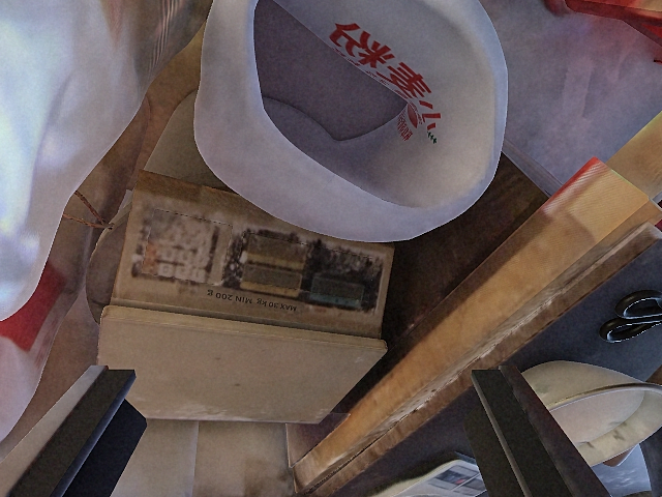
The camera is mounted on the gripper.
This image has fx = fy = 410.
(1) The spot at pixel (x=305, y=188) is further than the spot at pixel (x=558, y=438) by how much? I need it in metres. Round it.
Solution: 0.28m.
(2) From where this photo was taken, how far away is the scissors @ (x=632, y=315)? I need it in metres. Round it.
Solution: 0.41m.
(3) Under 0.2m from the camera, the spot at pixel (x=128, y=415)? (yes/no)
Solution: Yes.
